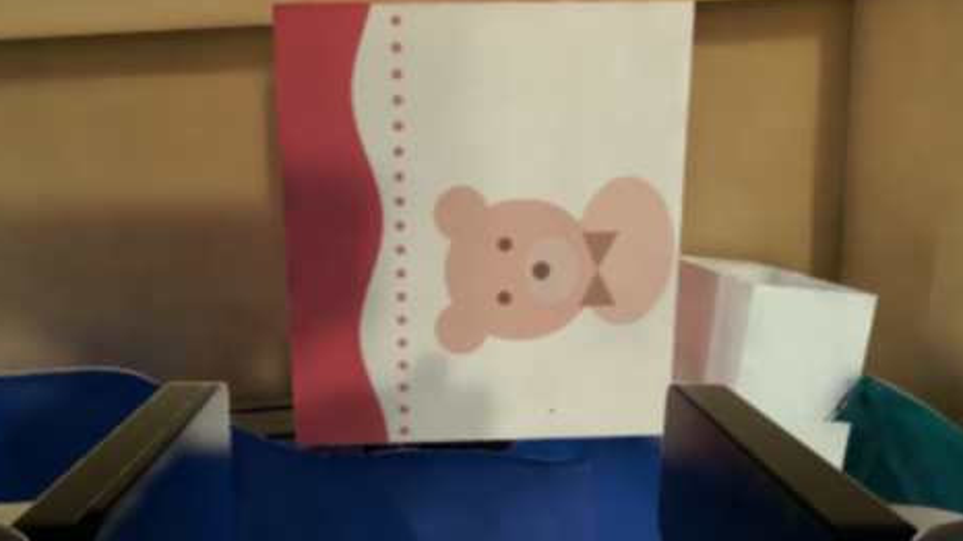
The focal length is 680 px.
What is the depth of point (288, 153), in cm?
19.1
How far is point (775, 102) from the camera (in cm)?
25.9
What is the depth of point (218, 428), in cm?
8.2
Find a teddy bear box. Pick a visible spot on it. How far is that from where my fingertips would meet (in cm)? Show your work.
Where the fingertips would meet: at (442, 443), depth ≈ 9.2 cm
Teddy bear box: at (422, 205), depth ≈ 19.5 cm
Ahead = object depth - fingertip depth = 19.5 - 9.2 = 10.3 cm
Right of the fingertips ≈ -0.2 cm
Down from the fingertips ≈ -4.3 cm
Distance = sqrt(ahead^2 + right^2 + down^2) = sqrt(10.3^2 + (-0.2)^2 + (-4.3)^2) = 11.2 cm
